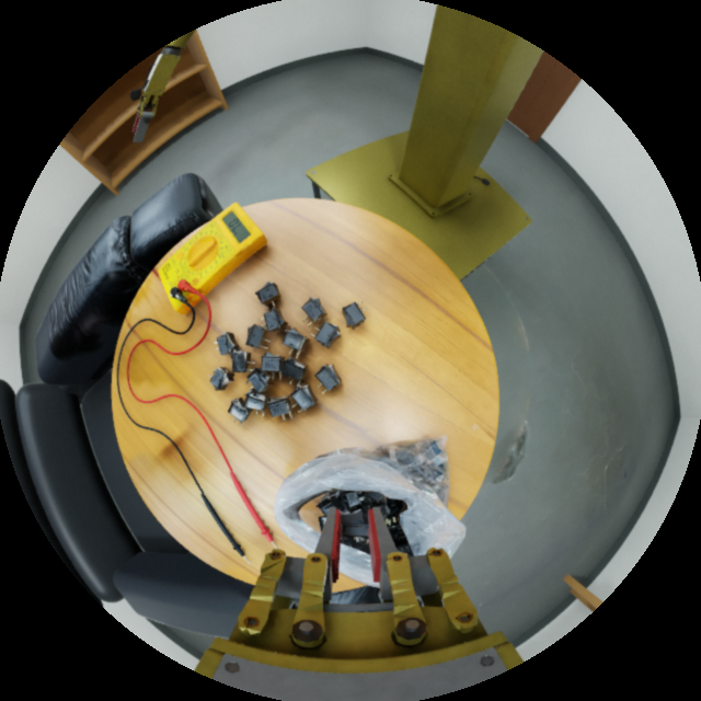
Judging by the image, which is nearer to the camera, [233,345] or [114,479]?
[233,345]

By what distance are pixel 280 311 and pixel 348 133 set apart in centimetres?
127.6

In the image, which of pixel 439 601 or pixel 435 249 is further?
pixel 435 249

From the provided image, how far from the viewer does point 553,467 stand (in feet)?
2.41

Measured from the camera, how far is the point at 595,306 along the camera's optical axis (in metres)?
0.82

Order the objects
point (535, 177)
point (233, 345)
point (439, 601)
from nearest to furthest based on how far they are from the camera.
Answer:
point (439, 601), point (233, 345), point (535, 177)

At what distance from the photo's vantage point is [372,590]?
0.20 meters

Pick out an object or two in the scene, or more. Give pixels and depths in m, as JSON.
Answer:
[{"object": "yellow multimeter", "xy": [194, 260], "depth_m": 0.209}]

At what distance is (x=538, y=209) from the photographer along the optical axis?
873 millimetres

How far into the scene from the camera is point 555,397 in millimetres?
770

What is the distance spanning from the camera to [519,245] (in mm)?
842

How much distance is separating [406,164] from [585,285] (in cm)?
114.8

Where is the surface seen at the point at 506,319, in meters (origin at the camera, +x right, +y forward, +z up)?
(0.596, 0.804, 0.119)

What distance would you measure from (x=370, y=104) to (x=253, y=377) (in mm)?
1703

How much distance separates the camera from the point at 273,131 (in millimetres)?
921

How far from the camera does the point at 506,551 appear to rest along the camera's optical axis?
69.0 cm

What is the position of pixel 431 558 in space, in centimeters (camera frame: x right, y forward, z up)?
(3.8, 8.3, -9.9)

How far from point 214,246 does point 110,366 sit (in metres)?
0.49
